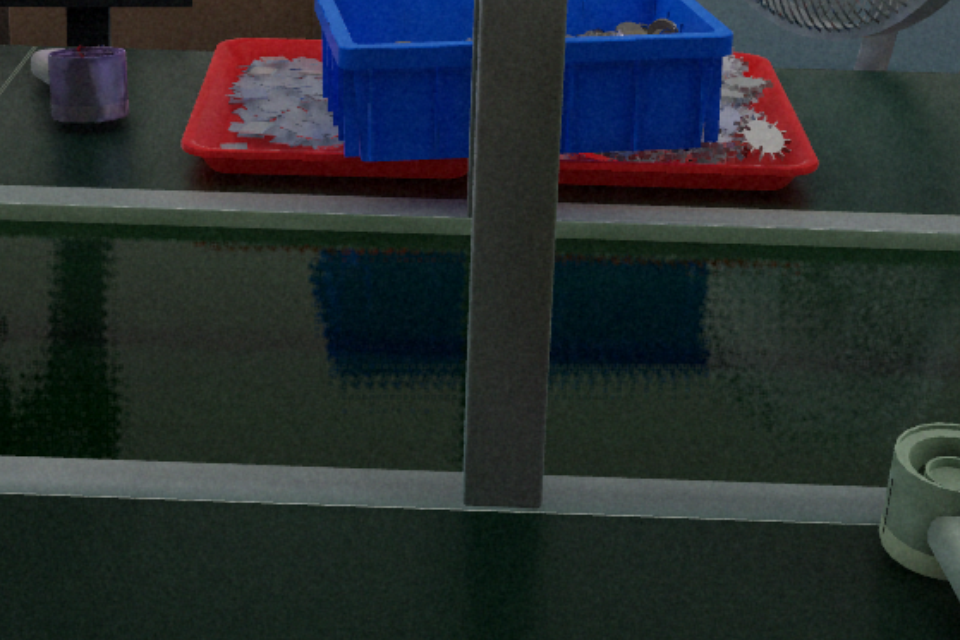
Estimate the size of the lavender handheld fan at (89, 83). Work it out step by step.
Actual size ≈ 6.2 cm
Endpoints: (49, 86), (126, 81)
Size in pixels = √((126 − 49)² + (86 − 81)²) = 77 px
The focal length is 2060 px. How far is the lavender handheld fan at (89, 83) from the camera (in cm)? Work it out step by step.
Depth = focal length × actual size ÷ size in pixels = 2060 × 6.2 ÷ 77 = 165.9 cm
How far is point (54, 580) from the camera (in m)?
1.008
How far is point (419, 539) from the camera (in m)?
1.055
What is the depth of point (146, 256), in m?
1.459
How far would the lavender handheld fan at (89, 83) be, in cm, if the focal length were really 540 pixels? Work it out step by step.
Depth = focal length × actual size ÷ size in pixels = 540 × 6.2 ÷ 77 = 43.5 cm
